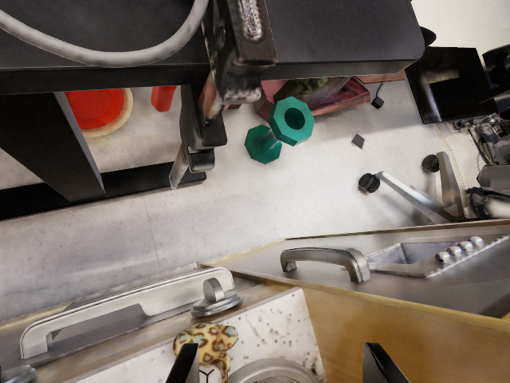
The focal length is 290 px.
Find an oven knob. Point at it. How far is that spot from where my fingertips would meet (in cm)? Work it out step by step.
Where the fingertips would meet: pixel (279, 350), depth ≈ 13.6 cm
Oven knob: pixel (213, 290), depth ≈ 29.6 cm
Ahead = object depth - fingertip depth = 29.6 - 13.6 = 16.0 cm
Right of the fingertips ≈ -5.4 cm
Down from the fingertips ≈ 2.6 cm
Straight-line distance = √(ahead² + right² + down²) = √(16.0² + (-5.4)² + 2.6²) = 17.1 cm
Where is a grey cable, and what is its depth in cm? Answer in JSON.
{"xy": [139, 60], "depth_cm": 10.3}
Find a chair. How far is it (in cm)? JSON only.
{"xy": [426, 207], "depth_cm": 101.0}
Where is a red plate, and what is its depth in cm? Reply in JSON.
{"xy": [117, 121], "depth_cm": 75.4}
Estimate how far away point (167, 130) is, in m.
0.851
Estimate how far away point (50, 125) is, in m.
0.311
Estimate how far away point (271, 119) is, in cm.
75.8
